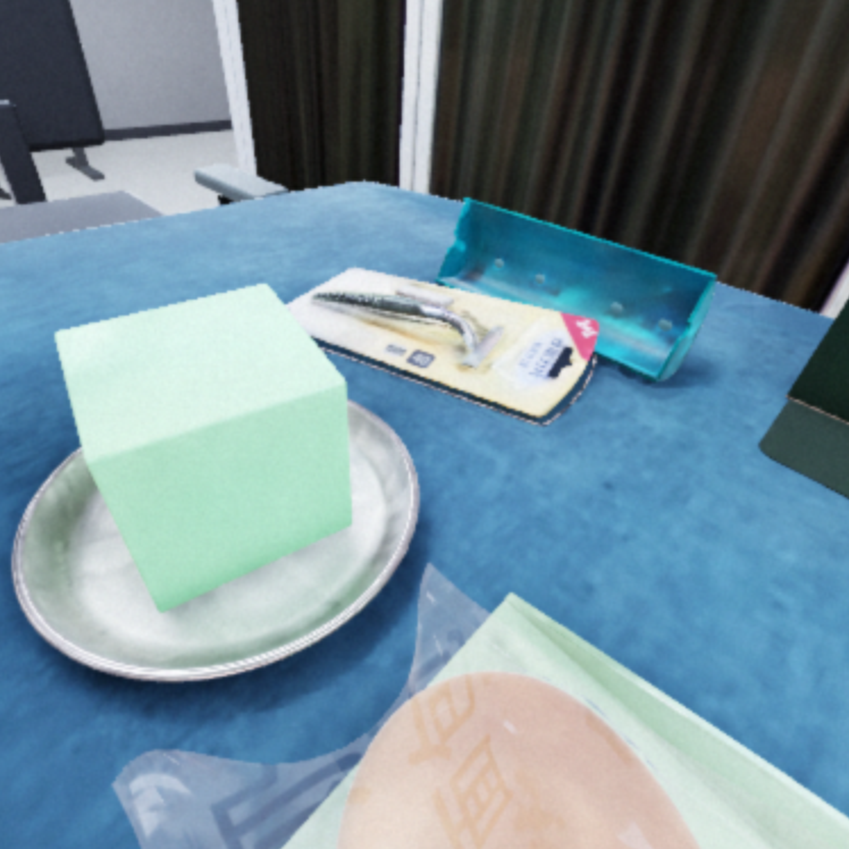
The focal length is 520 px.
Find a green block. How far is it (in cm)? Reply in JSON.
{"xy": [198, 434], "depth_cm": 13.5}
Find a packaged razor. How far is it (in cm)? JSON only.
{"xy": [339, 314], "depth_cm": 32.5}
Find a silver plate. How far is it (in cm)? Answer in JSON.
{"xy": [62, 561], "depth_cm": 17.8}
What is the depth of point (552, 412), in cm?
26.2
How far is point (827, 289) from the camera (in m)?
0.41
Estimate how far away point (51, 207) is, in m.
1.12
